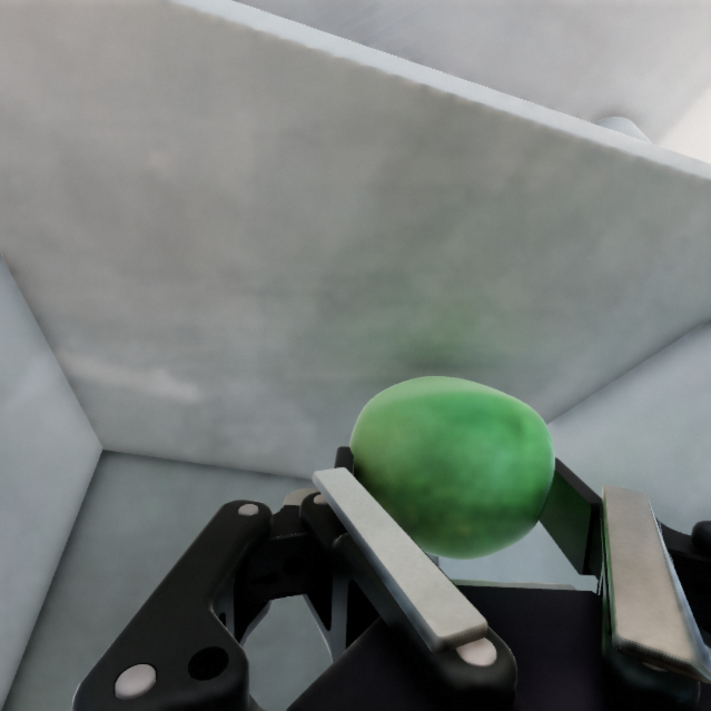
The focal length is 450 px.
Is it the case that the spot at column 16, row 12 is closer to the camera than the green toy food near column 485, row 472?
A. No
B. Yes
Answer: B
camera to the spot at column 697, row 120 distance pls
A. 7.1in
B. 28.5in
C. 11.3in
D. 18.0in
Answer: A
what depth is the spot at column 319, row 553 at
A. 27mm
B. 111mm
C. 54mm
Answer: B
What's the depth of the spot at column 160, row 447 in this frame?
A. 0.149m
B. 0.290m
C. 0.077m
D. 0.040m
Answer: B
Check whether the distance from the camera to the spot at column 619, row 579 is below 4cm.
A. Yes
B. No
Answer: B
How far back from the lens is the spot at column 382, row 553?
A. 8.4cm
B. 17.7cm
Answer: A
